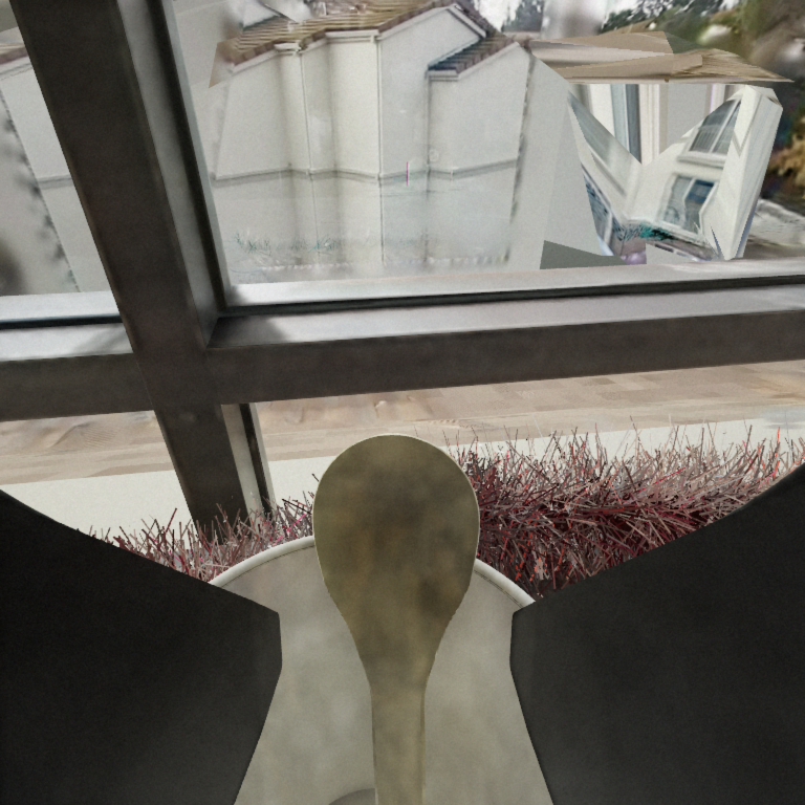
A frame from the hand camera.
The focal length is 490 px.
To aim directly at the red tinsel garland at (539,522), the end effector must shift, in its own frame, down.
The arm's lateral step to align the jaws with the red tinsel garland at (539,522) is 6.5 cm to the right.
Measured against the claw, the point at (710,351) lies right.
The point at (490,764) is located 6.2 cm from the end effector's fingertips.
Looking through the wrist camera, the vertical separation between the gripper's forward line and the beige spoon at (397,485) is 2.0 cm up.
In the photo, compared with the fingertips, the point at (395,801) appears lower.
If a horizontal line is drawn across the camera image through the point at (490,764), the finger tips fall above it.
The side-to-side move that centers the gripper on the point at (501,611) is 2.2 cm to the right.
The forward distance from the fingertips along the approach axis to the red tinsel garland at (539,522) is 13.2 cm.
